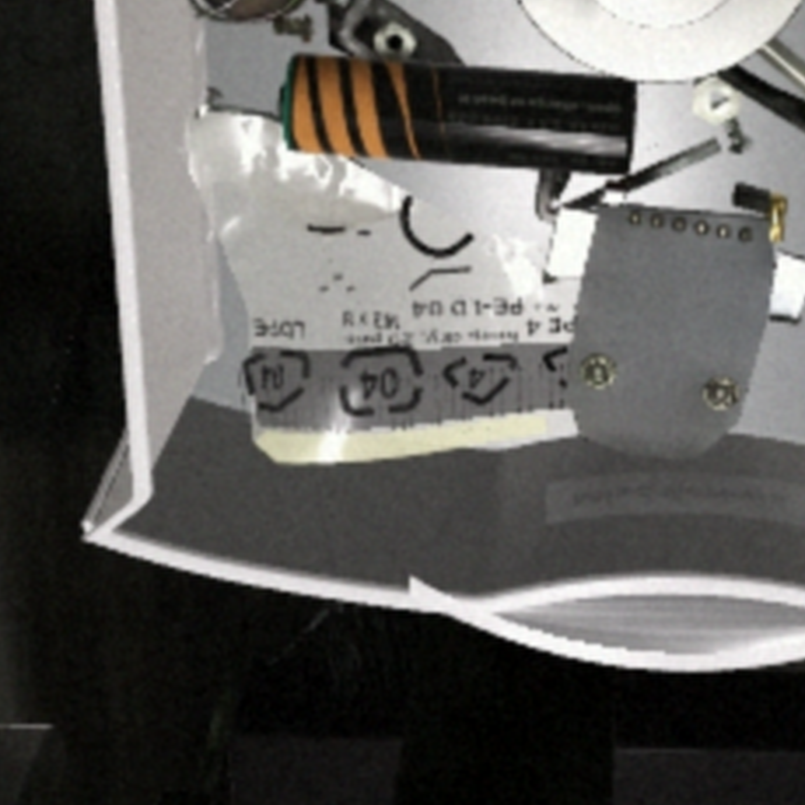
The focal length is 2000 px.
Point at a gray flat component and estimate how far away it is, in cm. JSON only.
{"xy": [666, 323], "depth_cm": 28.8}
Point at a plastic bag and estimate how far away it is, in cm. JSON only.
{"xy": [502, 358], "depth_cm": 29.8}
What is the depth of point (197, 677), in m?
1.479
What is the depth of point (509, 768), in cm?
83.1
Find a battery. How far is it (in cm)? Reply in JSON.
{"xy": [428, 124], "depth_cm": 27.9}
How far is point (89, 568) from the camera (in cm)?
144.2
